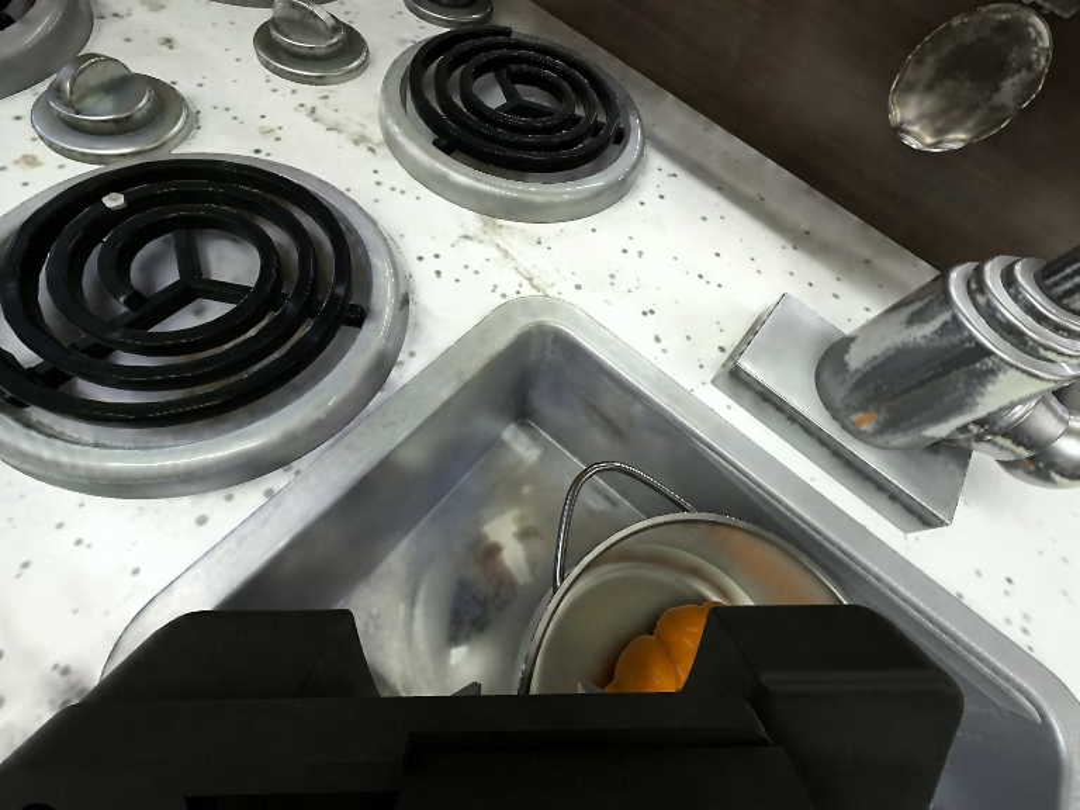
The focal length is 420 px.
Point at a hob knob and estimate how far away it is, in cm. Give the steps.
Position in the image: (121, 108)
Opposite edges: (78, 132), (128, 67)
Size in the image = √((128 - 78)² + (132 - 67)²) = 82 px
Real size ≈ 3.4 cm
Distance from the camera = focal length · real size / size in the image = 420 · 3.4 / 82 = 17.4 cm
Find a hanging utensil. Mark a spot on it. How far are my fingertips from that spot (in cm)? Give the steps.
Where the fingertips would meet: pixel (529, 693), depth ≈ 13.8 cm
Hanging utensil: pixel (992, 89), depth ≈ 14.6 cm
Forward = object depth - fingertip depth = 14.6 - 13.8 = 0.8 cm
Right of the fingertips ≈ 15.9 cm
Down from the fingertips ≈ -20.3 cm
Straight-line distance = √(forward² + right² + down²) = √(0.8² + 15.9² + (-20.3)²) = 25.8 cm
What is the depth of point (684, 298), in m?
0.189
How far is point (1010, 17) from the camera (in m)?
0.136
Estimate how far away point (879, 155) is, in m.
0.214
